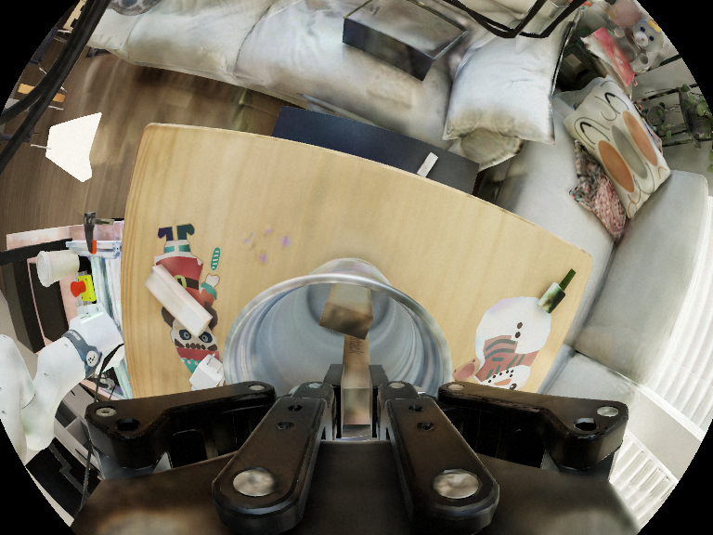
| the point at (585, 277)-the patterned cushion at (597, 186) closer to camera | point at (585, 277) |
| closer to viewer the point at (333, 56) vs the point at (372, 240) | point at (372, 240) |
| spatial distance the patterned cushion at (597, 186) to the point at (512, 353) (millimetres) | 873 |
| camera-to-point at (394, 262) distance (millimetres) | 212 |
